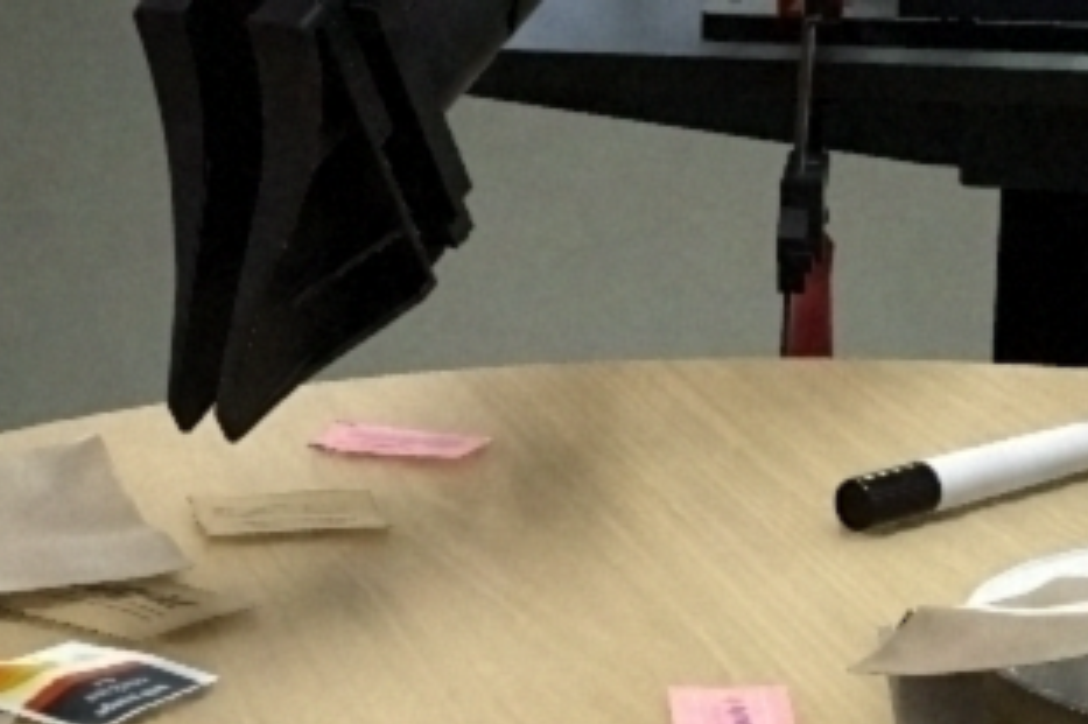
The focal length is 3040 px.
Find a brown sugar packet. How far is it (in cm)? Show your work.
Pixel: (351, 515)
Edges: (196, 516), (377, 507)
Apparent span = √((377 − 196)² + (516 − 507)²) = 181 px
True span ≈ 6.2 cm
Distance from the camera = focal length × true span / apparent span = 3040 × 6.2 / 181 = 104.1 cm
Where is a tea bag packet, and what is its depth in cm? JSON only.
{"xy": [75, 673], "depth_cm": 86.8}
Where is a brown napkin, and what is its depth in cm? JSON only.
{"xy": [64, 533], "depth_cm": 101.5}
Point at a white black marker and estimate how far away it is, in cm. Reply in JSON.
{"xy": [1002, 477], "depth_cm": 107.1}
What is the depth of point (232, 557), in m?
1.000
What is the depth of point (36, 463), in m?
1.071
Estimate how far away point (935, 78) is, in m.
1.307
